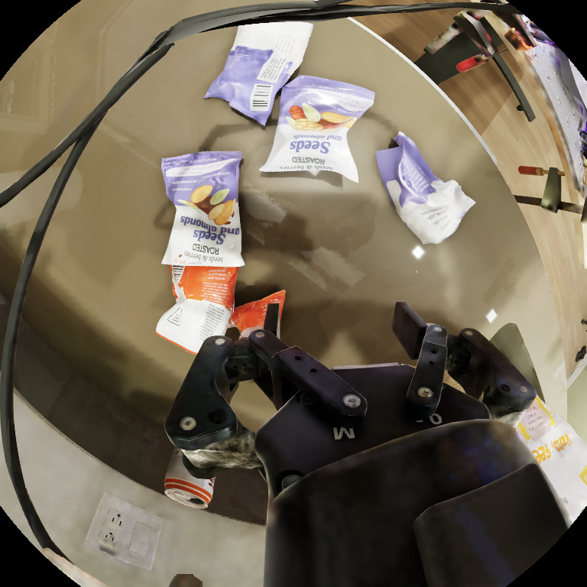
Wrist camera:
Q: Does the extended centerline of the gripper come within 4 cm of the spot at pixel (264, 271)? (Y/N)
A: N
Q: Does the extended centerline of the gripper come within 4.8 cm of the snack pack at (427, 202)? (Y/N)
A: N
Q: The spot at pixel (467, 224): how do the jaws need to move on all three axes to get there?
A: right by 16 cm; up by 6 cm; forward by 7 cm
Q: Along the viewing direction, how far away is the snack pack at (427, 202)?
A: around 18 cm
Q: Compute the depth of the spot at pixel (548, 303) in camera coordinates.
A: around 26 cm
Q: Give the along-axis distance from the fingertip plane to the spot at pixel (264, 271).
A: around 8 cm
Q: How far should you strafe to line up with the spot at pixel (548, 303)?
A: right by 40 cm
